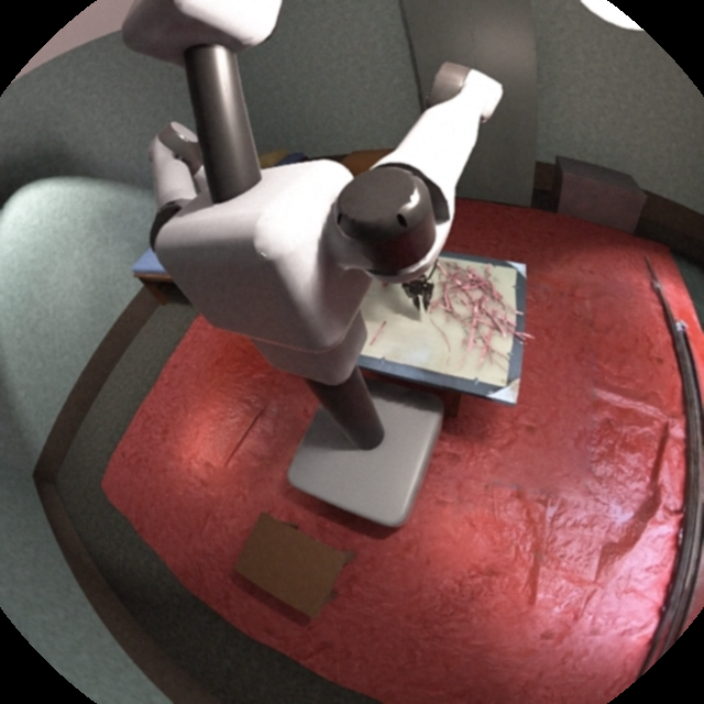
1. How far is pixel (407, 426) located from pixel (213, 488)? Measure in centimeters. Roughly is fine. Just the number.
106
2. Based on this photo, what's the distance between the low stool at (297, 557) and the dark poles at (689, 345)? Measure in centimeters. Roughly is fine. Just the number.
245
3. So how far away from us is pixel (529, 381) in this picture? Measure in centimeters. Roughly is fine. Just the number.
129
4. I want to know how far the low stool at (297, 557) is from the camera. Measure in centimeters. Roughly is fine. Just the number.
85
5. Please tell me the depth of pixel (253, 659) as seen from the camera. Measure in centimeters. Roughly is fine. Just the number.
78
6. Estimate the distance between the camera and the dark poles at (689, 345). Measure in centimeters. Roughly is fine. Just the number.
102
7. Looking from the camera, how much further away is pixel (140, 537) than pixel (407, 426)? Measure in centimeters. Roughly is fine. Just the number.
17
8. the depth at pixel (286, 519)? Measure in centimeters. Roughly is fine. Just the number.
118
